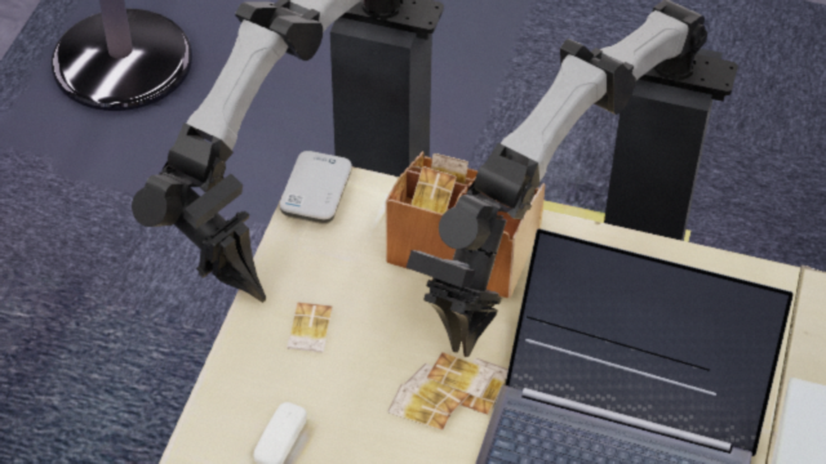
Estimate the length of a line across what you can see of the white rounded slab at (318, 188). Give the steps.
Real size ≈ 8.8 cm
Edges: (290, 177), (341, 197)
Size in the image = √((341 - 290)² + (197 - 177)²) = 55 px
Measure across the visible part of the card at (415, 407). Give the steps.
Real size ≈ 8.7 cm
Edges: (393, 397), (447, 422)
Size in the image = √((447 - 393)² + (422 - 397)²) = 60 px
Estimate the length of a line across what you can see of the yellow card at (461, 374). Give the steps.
Real size ≈ 8.6 cm
Edges: (433, 364), (489, 385)
Size in the image = √((489 - 433)² + (385 - 364)²) = 60 px
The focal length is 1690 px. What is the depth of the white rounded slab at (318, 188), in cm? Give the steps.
Depth = focal length · real size / size in the image = 1690 · 8.8 / 55 = 270.4 cm
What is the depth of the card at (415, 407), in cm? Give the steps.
Depth = focal length · real size / size in the image = 1690 · 8.7 / 60 = 245.0 cm
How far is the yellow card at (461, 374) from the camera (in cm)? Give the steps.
Depth = focal length · real size / size in the image = 1690 · 8.6 / 60 = 242.2 cm
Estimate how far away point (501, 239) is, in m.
2.409
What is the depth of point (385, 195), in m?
2.636
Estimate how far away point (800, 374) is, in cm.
242.4
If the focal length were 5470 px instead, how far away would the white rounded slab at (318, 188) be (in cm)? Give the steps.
Depth = focal length · real size / size in the image = 5470 · 8.8 / 55 = 875.2 cm
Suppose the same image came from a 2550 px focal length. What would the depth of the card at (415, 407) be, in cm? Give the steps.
Depth = focal length · real size / size in the image = 2550 · 8.7 / 60 = 369.8 cm
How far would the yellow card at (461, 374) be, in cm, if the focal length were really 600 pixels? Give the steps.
Depth = focal length · real size / size in the image = 600 · 8.6 / 60 = 86.0 cm
